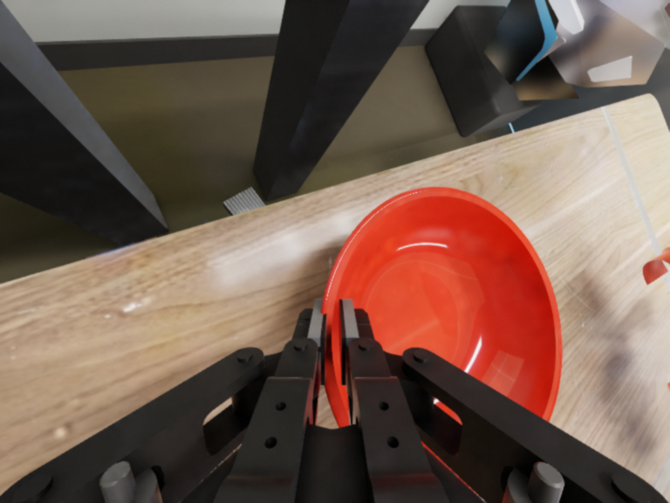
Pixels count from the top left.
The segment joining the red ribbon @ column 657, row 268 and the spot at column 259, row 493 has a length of 430 millimetres.
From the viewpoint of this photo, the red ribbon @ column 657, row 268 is 280 millimetres away.
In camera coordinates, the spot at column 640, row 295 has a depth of 367 millimetres.
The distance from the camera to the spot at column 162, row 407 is 69 millimetres.
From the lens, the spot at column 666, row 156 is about 470 millimetres away.
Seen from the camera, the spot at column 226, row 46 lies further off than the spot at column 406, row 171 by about 792 millimetres.
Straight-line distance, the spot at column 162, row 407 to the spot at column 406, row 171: 234 millimetres.
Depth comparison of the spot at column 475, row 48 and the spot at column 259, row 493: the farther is the spot at column 475, row 48.
